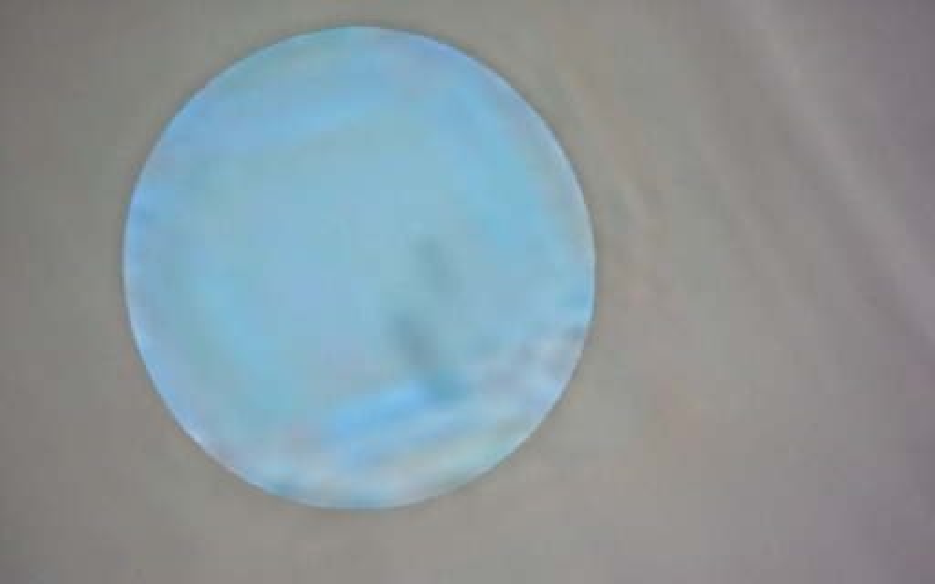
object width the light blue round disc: 76 millimetres
